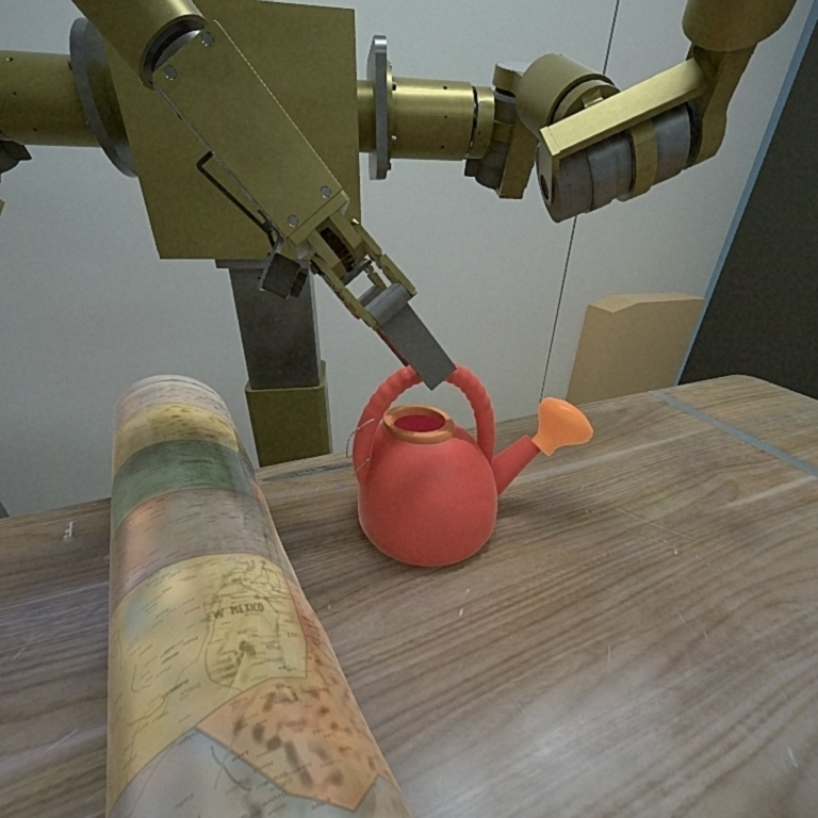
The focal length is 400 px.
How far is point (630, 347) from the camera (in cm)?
157.9
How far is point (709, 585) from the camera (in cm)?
31.1
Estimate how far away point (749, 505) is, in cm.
39.2
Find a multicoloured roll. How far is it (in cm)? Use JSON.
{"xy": [206, 698], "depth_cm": 14.9}
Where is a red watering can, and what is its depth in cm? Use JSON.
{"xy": [418, 494], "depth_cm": 29.8}
